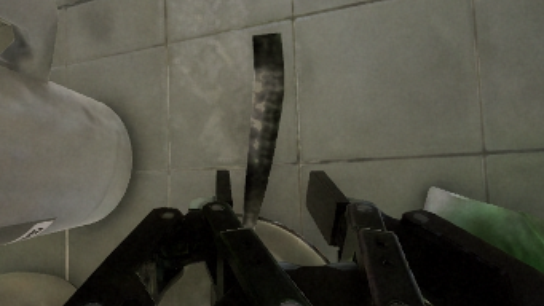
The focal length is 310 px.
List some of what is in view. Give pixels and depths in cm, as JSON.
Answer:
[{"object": "grey spoon", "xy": [262, 161], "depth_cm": 16.9}]

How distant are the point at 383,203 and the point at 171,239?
6.50 inches

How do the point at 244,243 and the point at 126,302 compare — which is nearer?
the point at 126,302

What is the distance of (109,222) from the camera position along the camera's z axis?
0.26m

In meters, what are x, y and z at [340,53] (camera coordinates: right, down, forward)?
(0.042, -0.070, 0.248)

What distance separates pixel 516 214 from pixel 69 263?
324mm

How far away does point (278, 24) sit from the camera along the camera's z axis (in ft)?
0.84

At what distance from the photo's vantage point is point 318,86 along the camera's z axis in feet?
0.81

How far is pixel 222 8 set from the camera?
0.866ft

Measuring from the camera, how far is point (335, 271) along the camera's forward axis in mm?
100

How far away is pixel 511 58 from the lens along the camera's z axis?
9.29 inches

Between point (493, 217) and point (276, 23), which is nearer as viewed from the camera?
point (493, 217)

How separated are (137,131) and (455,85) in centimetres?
23.5

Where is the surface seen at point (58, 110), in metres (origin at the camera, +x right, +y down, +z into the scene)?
(-0.141, -0.028, 0.179)

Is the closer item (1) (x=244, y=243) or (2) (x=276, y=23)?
(1) (x=244, y=243)

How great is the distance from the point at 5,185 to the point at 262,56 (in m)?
0.15

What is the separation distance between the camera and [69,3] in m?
0.29

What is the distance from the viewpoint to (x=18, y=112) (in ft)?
0.48
